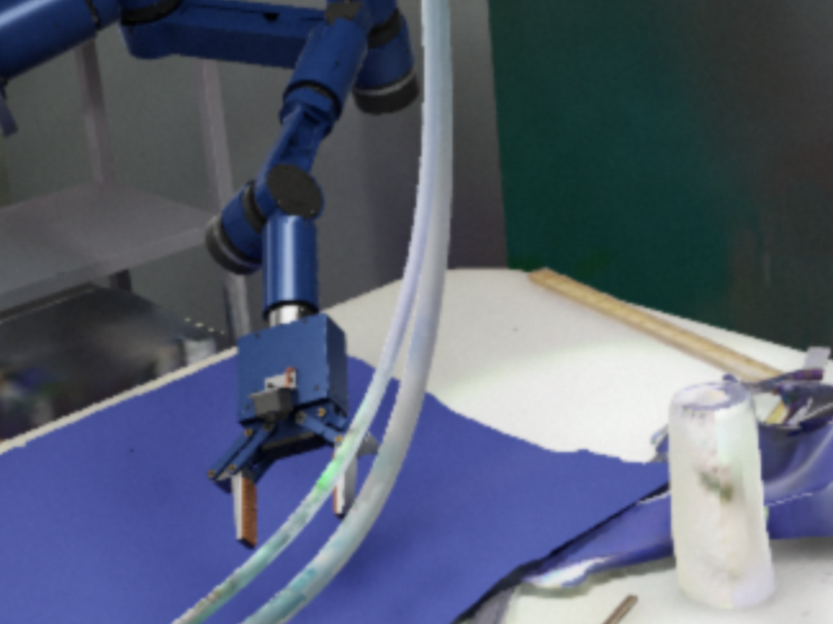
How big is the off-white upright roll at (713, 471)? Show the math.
Actual span: about 18.9 cm
Endpoints: (704, 383), (729, 608)
Apparent span = sqrt((729 - 704)^2 + (608 - 383)^2) = 226 px
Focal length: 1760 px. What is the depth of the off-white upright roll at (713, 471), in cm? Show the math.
Distance = focal length * actual span / apparent span = 1760 * 18.9 / 226 = 147.2 cm
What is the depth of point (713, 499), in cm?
140.8
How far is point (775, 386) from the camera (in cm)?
173.9
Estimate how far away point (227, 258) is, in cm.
159.1
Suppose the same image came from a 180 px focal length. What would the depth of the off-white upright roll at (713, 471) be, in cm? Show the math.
Distance = focal length * actual span / apparent span = 180 * 18.9 / 226 = 15.1 cm
